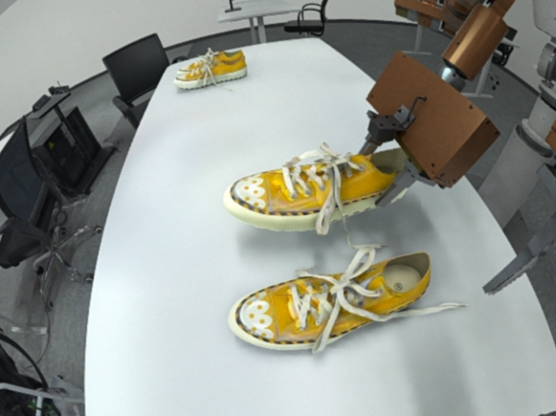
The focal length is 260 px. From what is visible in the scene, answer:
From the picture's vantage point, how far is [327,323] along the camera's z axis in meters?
0.242

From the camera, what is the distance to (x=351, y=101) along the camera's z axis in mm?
610

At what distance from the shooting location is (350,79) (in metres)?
0.698

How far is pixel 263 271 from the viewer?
348 millimetres

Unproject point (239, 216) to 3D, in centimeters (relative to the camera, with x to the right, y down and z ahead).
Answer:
(-4.4, 1.0, 29.6)

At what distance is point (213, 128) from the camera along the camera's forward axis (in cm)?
58.5

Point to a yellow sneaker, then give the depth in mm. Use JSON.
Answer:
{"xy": [366, 284], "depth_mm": 253}

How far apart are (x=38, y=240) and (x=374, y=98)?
56.48 inches

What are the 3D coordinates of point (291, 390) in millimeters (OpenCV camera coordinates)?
(17, 208, 245)

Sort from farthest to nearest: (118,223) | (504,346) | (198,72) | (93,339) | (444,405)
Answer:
1. (198,72)
2. (118,223)
3. (93,339)
4. (504,346)
5. (444,405)

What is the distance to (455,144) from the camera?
7.58 inches

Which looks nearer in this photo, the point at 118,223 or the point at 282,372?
the point at 282,372

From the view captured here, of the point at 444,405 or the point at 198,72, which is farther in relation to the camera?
the point at 198,72

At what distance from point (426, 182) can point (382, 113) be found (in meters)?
0.100

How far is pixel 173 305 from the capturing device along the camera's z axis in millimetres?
324

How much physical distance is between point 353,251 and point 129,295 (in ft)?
1.118

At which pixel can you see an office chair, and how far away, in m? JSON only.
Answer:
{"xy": [26, 221], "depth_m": 0.812}

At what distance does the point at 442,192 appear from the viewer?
40.2 centimetres

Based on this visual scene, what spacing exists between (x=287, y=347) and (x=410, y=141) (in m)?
0.255
